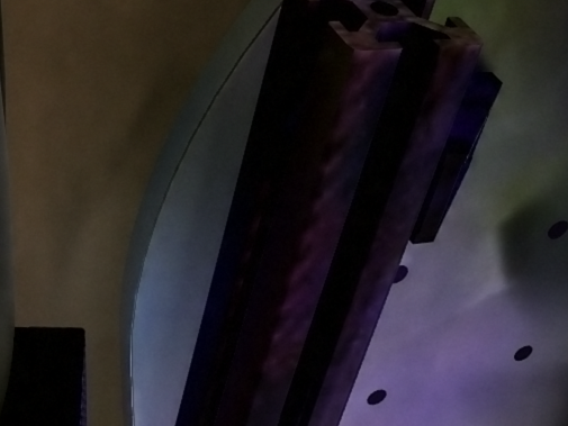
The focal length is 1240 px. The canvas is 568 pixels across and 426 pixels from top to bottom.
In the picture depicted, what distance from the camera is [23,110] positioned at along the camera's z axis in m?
0.215

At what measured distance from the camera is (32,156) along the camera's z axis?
0.726 ft

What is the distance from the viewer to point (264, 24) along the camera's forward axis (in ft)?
0.712

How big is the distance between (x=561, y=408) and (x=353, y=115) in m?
0.164

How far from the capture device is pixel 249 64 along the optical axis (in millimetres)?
221

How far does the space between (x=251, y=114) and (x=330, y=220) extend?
2.6 cm

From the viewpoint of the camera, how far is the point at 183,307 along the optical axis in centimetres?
25.2

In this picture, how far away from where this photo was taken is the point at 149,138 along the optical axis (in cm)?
23.1

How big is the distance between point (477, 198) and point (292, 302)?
61mm

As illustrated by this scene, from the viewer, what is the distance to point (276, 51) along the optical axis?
8.56 inches

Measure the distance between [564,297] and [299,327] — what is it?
0.323 feet

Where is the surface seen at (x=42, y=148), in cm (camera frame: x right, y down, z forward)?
(-4.3, -1.2, 22.1)

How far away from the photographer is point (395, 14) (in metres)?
0.209

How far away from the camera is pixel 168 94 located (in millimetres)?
227

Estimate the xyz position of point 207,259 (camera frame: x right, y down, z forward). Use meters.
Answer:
(-0.015, 0.009, 0.246)

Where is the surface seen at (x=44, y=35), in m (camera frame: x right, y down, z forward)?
(-0.040, -0.030, 0.207)
